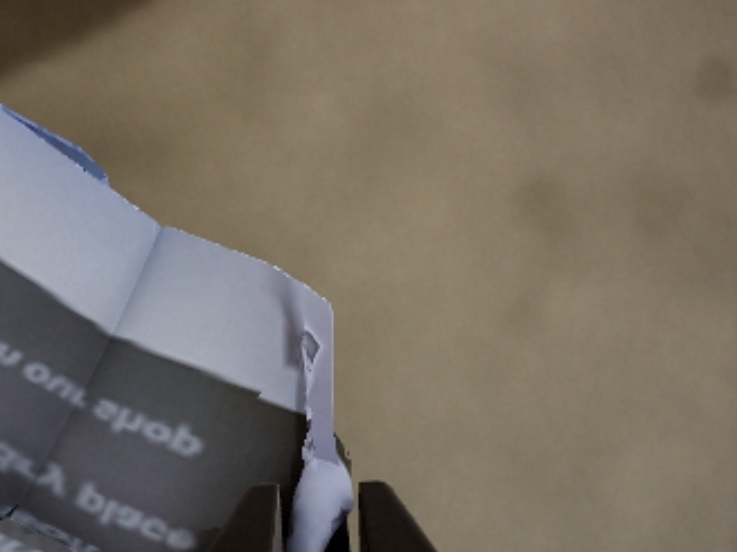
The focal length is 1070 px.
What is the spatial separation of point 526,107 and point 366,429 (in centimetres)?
7.5

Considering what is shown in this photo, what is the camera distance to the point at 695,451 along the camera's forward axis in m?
0.237

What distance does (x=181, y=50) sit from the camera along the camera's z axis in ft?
0.640

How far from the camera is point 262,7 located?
0.202 meters

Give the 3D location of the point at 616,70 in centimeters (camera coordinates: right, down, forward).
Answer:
(5.3, -4.4, 23.4)

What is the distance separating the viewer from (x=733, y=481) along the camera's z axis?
0.240 metres

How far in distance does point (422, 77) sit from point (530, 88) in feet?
0.082

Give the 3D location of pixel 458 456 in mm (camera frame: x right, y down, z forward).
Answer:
(17, 35, 214)

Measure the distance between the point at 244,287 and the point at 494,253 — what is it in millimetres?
101

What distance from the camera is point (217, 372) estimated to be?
12.8 centimetres

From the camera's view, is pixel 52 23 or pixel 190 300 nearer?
pixel 190 300

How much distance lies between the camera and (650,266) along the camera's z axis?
0.235 metres

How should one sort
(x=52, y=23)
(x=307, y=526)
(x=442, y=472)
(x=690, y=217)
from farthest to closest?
1. (x=690, y=217)
2. (x=442, y=472)
3. (x=52, y=23)
4. (x=307, y=526)

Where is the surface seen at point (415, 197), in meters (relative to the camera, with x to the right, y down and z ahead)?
(0.009, -0.016, 0.213)

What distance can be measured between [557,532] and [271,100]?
0.104m

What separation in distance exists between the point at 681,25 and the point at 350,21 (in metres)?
0.080

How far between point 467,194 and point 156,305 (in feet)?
0.329

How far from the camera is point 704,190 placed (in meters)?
0.242

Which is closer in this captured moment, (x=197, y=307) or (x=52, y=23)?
(x=197, y=307)

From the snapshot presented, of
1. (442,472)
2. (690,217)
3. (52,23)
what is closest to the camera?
(52,23)

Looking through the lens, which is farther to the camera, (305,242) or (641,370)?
(641,370)

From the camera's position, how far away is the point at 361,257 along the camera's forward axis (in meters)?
0.208

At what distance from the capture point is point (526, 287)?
22.2 centimetres
